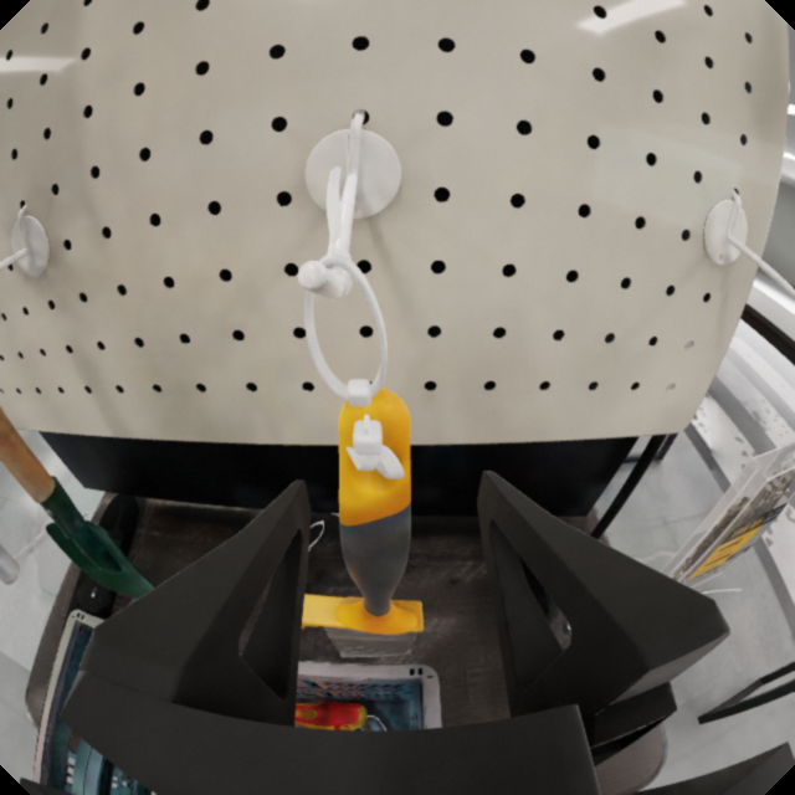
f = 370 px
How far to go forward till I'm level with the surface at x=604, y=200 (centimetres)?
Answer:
6
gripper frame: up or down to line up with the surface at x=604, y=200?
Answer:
up
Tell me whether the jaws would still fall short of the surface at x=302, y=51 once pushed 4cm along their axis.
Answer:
yes
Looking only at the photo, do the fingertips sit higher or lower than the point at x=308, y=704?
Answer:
higher
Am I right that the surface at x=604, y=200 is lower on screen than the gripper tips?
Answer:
no
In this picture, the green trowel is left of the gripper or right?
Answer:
left
